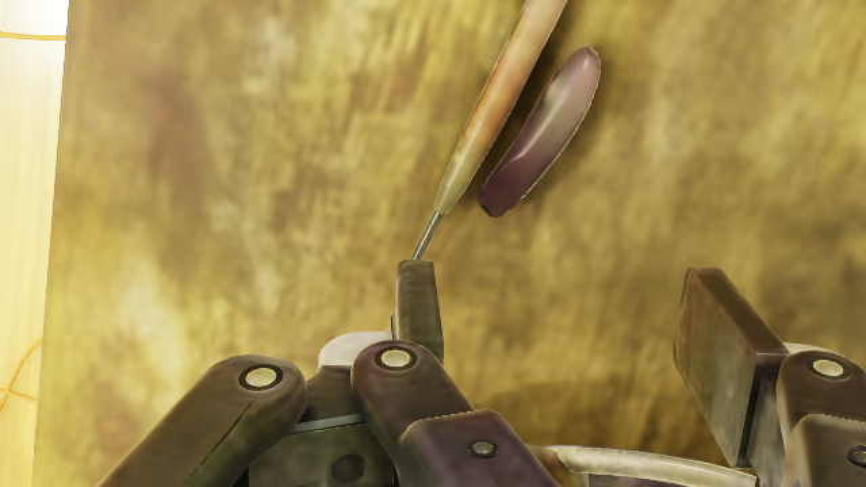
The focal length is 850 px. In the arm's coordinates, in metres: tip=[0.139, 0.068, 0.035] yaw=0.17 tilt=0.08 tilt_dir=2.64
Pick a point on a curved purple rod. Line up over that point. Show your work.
Curved purple rod: pixel (532, 163)
Going straight down, the gripper lands at: (527, 208)
Error right in the picture ≈ -0.001 m
Error up in the picture ≈ 0.016 m
Picture right, in the arm's axes = (cos(yaw), sin(yaw)) = (cos(0.17), sin(0.17)) = (0.986, 0.169)
Picture up, in the arm's axes = (-sin(yaw), cos(yaw)) = (-0.169, 0.986)
Move = error right × picture right + error up × picture up = -0.001 × (0.986, 0.169) + 0.016 × (-0.169, 0.986) = (-0.004, 0.016) m
Goal = tip + move = (0.139, 0.068) + (-0.004, 0.016) = (0.135, 0.084) m
Length of the move = √((-0.004)² + 0.016²) = 0.016 m
Lined up to begin with (within 0.02 m)? 0.016 < 0.02, so yes
